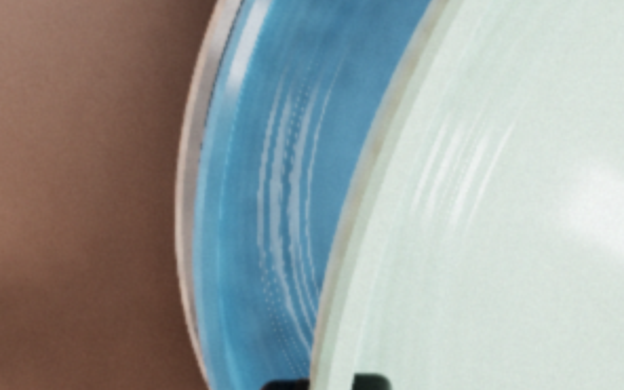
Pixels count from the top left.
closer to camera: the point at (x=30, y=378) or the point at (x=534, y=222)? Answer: the point at (x=534, y=222)
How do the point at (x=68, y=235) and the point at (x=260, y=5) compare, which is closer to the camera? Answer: the point at (x=260, y=5)
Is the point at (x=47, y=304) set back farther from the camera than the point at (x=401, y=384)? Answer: yes
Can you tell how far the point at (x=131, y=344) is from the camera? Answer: ~0.175 m
